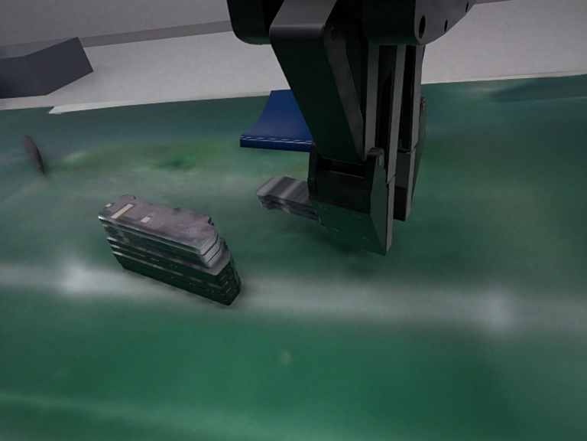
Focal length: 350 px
I want to know how far the tweezers at (27, 140) is from the camera. [mm] Write numbers in words. Three hundred sixty-one millimetres.
Along the viewing direction, how far away is pixel (387, 214)? [mm] Write numbers in words. One hundred forty-three millimetres.
What's the distance from my viewpoint to pixel (157, 277)? [mm] Write numbers in words. One hundred eighty millimetres.
For this image, determine the depth of pixel (257, 124). [mm] Write numbers in words. Three hundred twenty-five millimetres.
Give me the depth of pixel (293, 65). [mm] Write numbers in words. Ninety-three millimetres.
Report the depth value at pixel (145, 232). [mm] Write numbers in words. One hundred fifty-eight millimetres.
What's the distance from my viewpoint to pixel (312, 60)? [mm] Write numbers in words. Eighty-eight millimetres.
